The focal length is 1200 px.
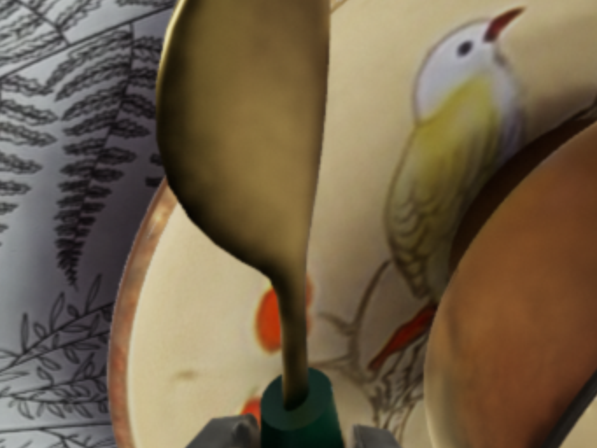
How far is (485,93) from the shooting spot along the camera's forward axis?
0.246 meters

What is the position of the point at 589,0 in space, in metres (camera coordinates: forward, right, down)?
(0.244, 0.059, -0.045)

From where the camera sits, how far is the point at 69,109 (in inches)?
8.23

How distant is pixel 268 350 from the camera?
0.258 metres

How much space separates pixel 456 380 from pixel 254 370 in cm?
5.0

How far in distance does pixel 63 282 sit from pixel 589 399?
10.2 cm

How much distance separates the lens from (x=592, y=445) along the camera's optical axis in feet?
0.983

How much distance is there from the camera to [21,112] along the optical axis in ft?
0.670

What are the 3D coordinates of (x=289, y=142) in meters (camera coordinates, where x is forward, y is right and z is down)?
(0.106, -0.001, -0.007)

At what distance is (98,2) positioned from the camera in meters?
0.199

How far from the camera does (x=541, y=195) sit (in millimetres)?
224

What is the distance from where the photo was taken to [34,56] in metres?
0.199

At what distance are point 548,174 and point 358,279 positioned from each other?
5.3cm
